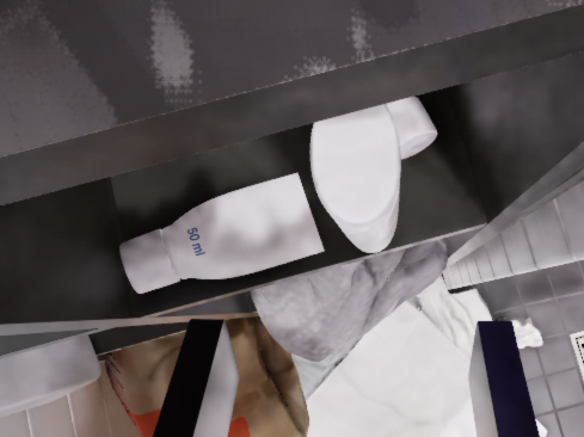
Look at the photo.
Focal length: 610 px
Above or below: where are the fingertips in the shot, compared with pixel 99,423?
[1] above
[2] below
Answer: 1
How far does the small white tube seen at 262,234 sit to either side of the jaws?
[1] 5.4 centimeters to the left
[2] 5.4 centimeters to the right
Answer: 1
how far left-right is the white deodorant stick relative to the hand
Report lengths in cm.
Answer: 0.6 centimeters to the left
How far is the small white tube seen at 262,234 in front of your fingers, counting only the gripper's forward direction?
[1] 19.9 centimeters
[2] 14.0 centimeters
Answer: 2
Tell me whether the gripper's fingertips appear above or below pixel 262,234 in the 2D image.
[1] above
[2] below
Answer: 2
